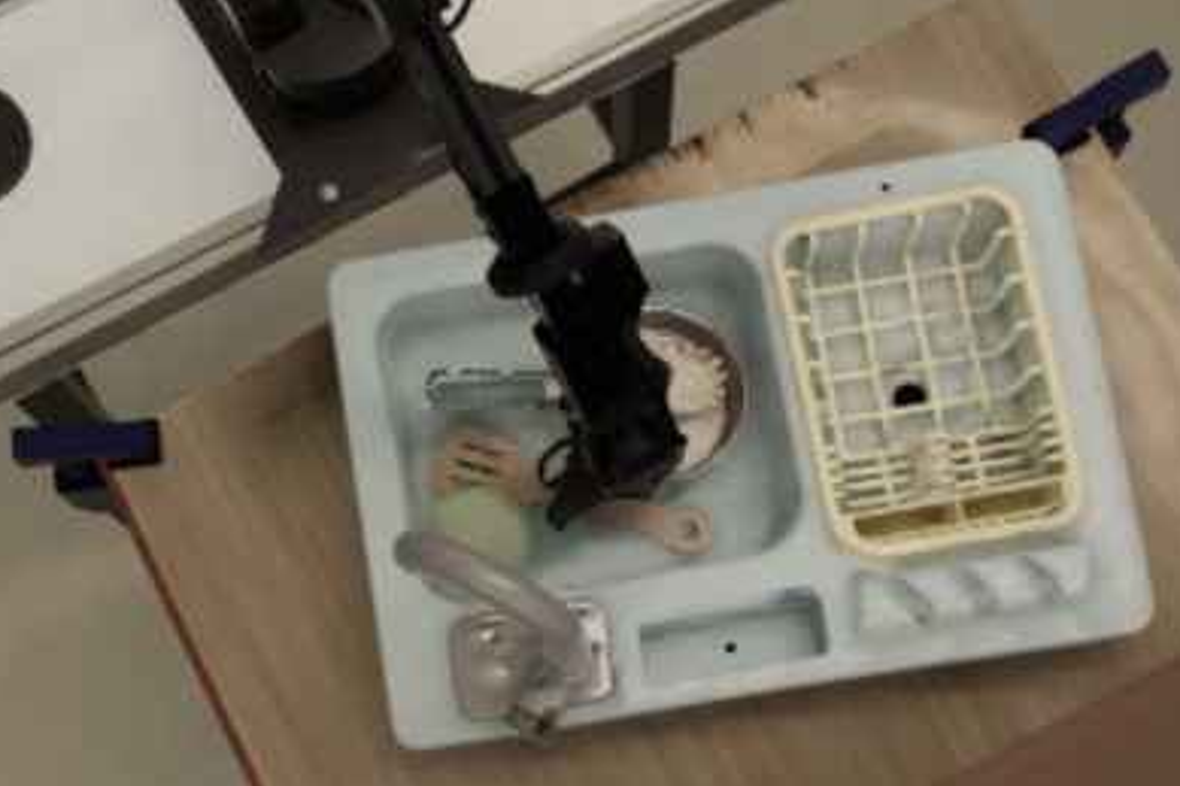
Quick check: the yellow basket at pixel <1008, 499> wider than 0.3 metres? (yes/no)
No.
